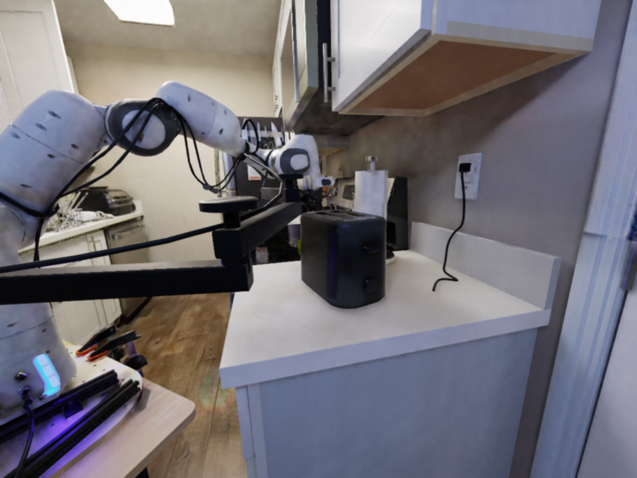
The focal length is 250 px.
What is the depth value of pixel [44, 283]?
A. 18cm B. 13cm
A.

Check whether the distance from the camera to the door at [369, 22] exceeds 30cm.
A. No B. Yes
B.

What's the camera's distance to the black toaster at [359, 270]?
A. 52cm B. 78cm
A.

